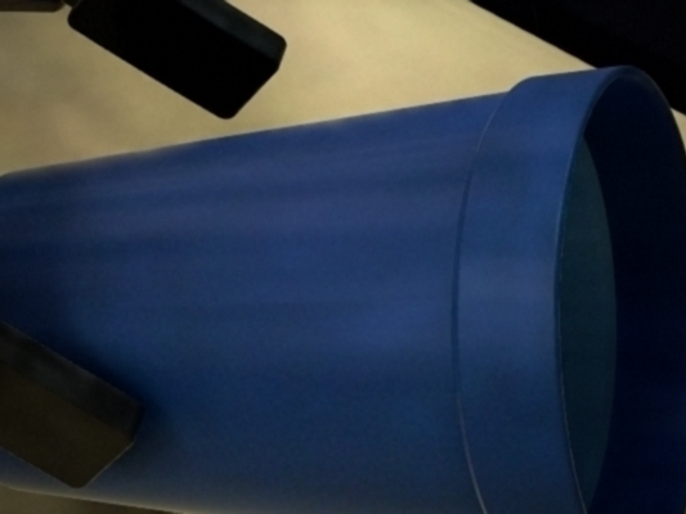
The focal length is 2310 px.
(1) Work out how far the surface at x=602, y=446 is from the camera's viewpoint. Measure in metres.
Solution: 0.413
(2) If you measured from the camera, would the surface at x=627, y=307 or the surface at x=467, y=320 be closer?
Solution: surface at x=467, y=320
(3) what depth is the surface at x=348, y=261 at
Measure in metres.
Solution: 0.360
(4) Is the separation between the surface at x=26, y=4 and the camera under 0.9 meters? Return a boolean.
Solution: true
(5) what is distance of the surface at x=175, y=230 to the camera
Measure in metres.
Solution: 0.380
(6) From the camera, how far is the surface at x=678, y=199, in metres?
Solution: 0.411
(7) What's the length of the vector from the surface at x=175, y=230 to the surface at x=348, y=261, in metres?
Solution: 0.035
